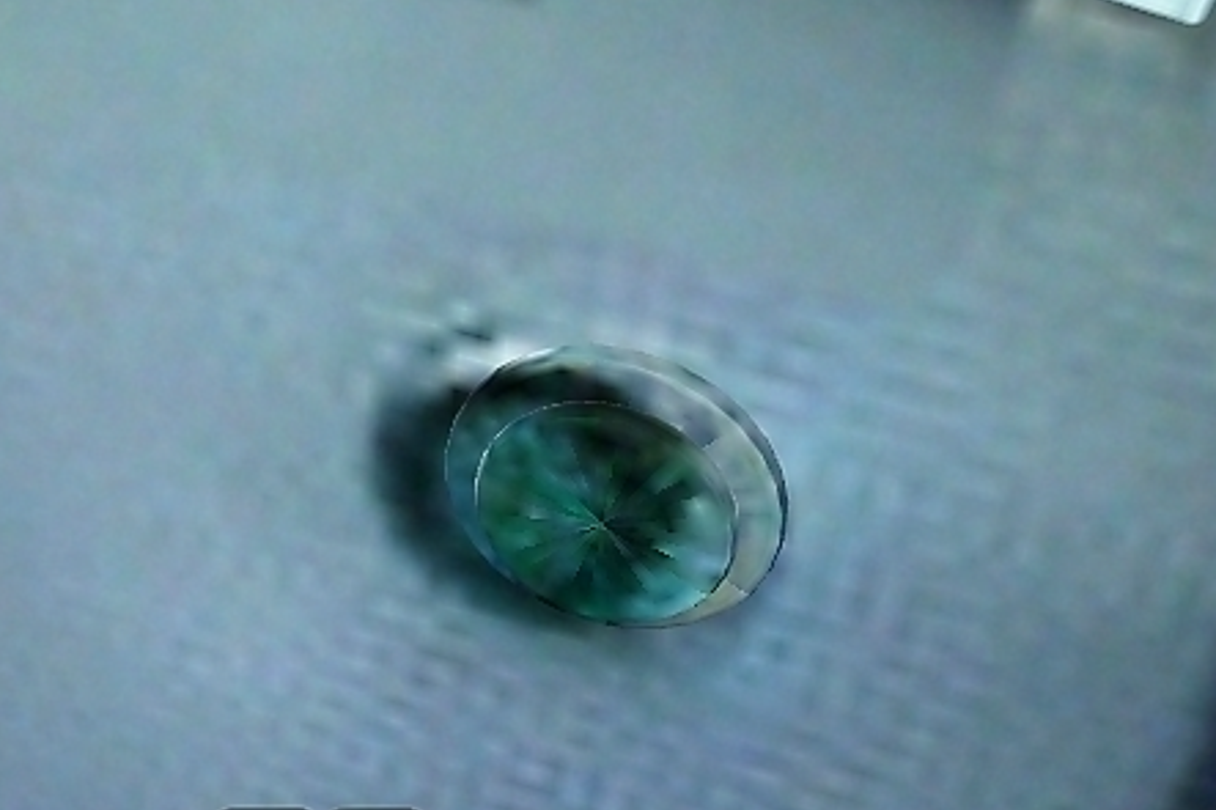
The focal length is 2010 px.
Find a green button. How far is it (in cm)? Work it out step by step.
Location: (569, 481)
Edges: (478, 468), (735, 554)
Size in the image = sqrt((735 - 478)**2 + (554 - 468)**2) = 271 px
Real size ~ 1.9 cm
Distance = focal length * real size / size in the image = 2010 * 1.9 / 271 = 14.1 cm
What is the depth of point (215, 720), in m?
0.17
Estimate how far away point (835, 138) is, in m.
0.13
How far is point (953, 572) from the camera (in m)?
0.14
